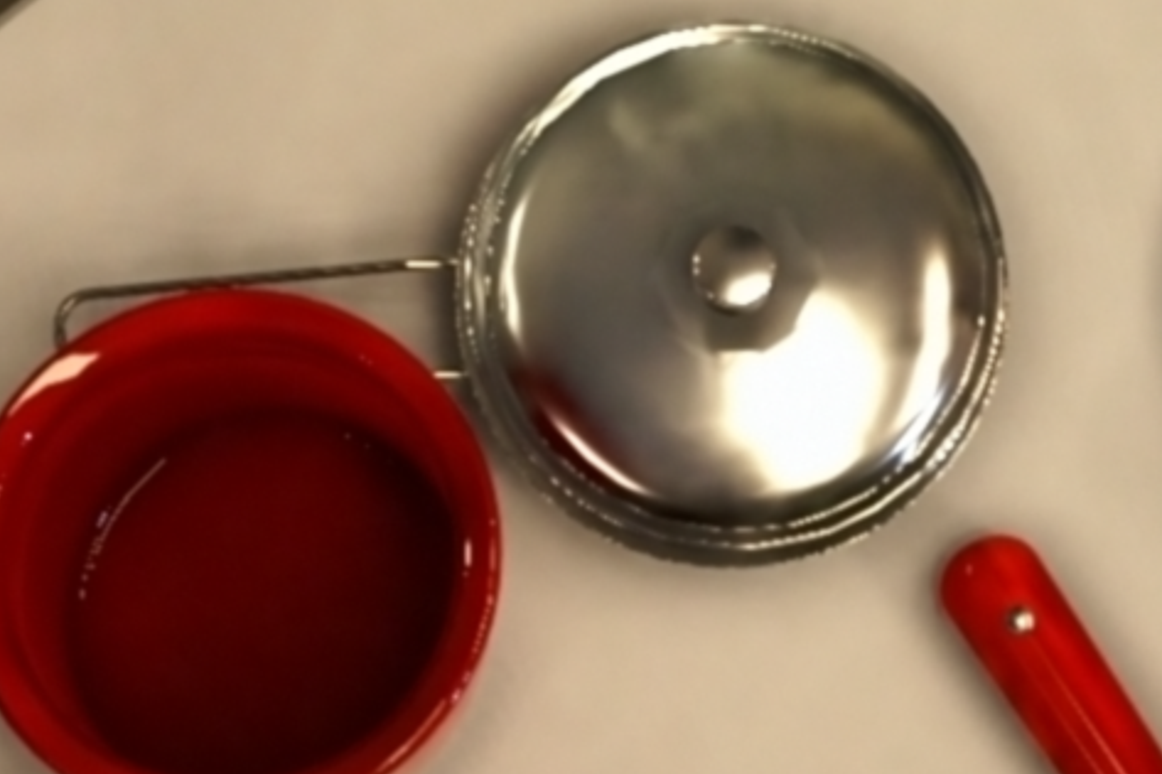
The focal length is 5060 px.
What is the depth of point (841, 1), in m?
0.94
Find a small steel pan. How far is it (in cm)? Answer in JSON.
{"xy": [814, 551], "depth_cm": 89.0}
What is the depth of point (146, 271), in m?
0.93
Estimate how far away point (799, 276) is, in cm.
89.3
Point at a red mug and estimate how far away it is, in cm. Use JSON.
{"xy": [239, 512], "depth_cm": 92.0}
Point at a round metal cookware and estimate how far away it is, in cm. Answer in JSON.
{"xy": [659, 367], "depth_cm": 89.1}
